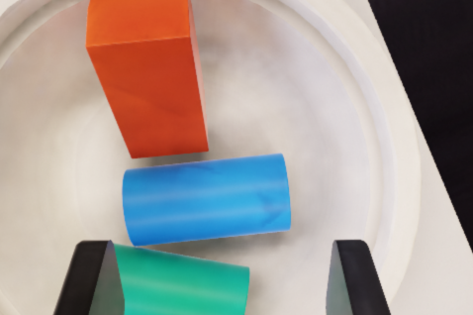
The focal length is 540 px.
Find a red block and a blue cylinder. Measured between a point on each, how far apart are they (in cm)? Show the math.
Red block: at (164, 69), depth ≈ 15.7 cm
Blue cylinder: at (149, 203), depth ≈ 18.7 cm
Offset across the image ≈ 4.0 cm
Depth offset = 18.7 - 15.7 = 3.0 cm
Distance = √(offset across the image² + depth offset²) = √(4.0² + 3.0²) = 5.0 cm
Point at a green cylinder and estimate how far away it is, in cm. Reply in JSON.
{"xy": [214, 302], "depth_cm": 19.0}
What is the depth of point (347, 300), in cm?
9.4
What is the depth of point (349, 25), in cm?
15.6
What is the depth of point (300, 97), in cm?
20.3
